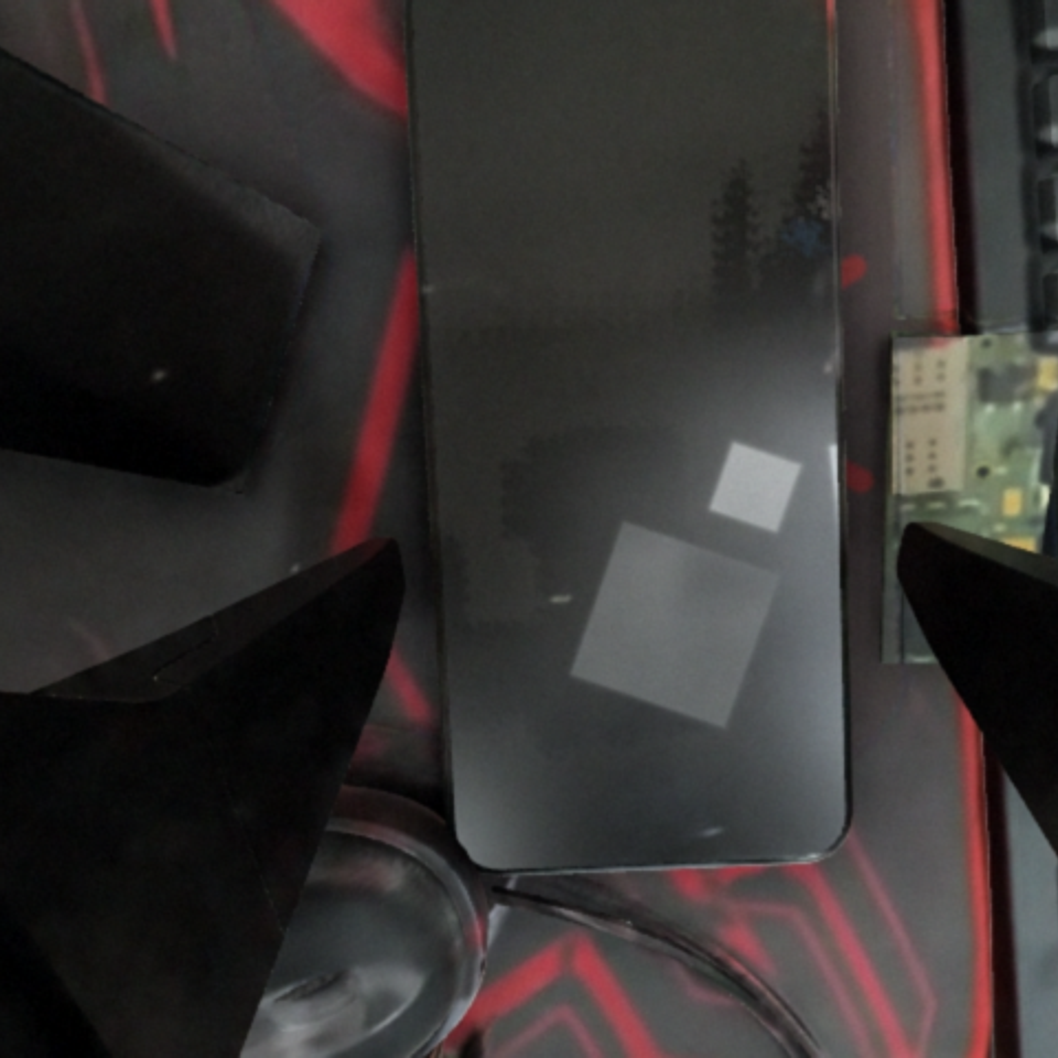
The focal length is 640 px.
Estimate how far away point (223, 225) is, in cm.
10.7
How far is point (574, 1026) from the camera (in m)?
0.131
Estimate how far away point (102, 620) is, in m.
0.123
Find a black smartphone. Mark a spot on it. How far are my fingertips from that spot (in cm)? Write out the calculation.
Where the fingertips would meet: at (651, 559), depth ≈ 11.2 cm
Black smartphone: at (662, 554), depth ≈ 11.7 cm
Forward = object depth - fingertip depth = 11.7 - 11.2 = 0.5 cm
Right of the fingertips ≈ 0.3 cm
Down from the fingertips ≈ -0.1 cm
Total distance = sqrt(forward^2 + right^2 + down^2) = sqrt(0.5^2 + 0.3^2 + (-0.1)^2) = 0.6 cm
